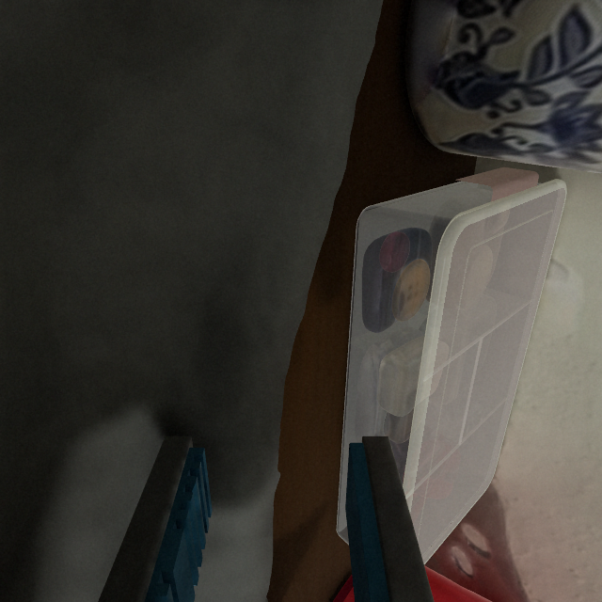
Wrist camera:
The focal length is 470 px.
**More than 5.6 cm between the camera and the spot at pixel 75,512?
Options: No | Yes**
Yes

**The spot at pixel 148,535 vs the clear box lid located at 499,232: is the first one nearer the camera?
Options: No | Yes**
Yes

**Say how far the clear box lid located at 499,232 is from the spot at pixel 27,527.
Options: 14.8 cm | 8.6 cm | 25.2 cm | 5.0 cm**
14.8 cm

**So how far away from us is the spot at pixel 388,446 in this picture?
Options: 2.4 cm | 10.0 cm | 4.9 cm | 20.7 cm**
10.0 cm

